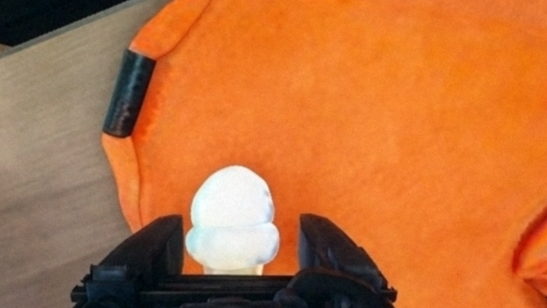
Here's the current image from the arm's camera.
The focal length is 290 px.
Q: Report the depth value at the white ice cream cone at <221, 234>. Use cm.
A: Somewhere near 11.3 centimetres.
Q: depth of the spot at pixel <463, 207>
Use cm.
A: 16.1 centimetres, roughly.
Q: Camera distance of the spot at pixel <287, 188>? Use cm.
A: Roughly 15.1 centimetres from the viewpoint.
